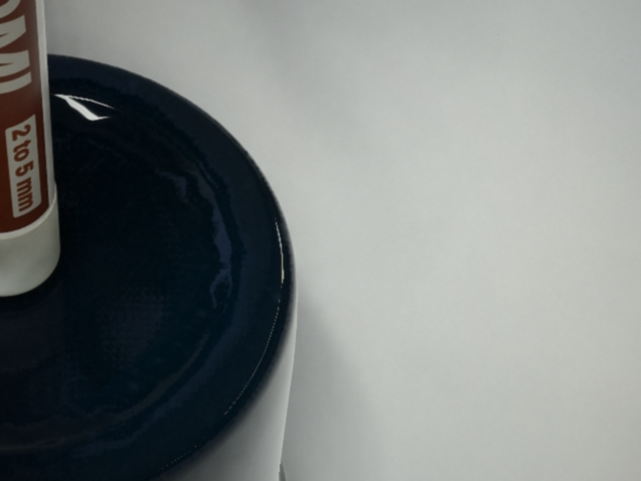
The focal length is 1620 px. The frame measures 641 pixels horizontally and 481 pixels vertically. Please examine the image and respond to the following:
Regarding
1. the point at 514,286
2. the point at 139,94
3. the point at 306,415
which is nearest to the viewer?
the point at 139,94

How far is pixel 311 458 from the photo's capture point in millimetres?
352

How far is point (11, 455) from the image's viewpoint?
0.243 meters

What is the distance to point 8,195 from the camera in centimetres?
23.9

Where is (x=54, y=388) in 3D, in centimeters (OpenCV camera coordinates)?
(-4.1, 2.3, 25.4)

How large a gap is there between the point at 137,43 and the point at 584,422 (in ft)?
0.494

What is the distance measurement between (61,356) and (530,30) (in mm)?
216

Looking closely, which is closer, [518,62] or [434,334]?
[434,334]

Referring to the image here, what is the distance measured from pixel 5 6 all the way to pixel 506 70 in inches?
9.23

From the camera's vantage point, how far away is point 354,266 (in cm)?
38.3

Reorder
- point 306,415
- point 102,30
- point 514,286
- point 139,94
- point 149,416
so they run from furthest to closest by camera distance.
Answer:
point 102,30, point 514,286, point 306,415, point 139,94, point 149,416

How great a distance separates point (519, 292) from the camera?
1.257ft

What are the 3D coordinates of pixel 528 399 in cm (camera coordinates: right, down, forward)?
(4.7, 3.6, 36.6)

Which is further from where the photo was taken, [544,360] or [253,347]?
[544,360]

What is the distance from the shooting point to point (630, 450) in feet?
1.183

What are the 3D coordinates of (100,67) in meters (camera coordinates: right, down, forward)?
(-0.039, -0.031, 0.290)

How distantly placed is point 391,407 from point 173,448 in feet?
0.398

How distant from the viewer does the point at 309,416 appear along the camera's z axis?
1.175ft

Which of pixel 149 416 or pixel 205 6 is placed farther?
pixel 205 6

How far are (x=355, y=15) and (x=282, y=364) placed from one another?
0.612 feet

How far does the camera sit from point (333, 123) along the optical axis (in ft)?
1.341

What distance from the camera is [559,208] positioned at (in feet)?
1.310

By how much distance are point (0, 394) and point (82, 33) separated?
0.604ft
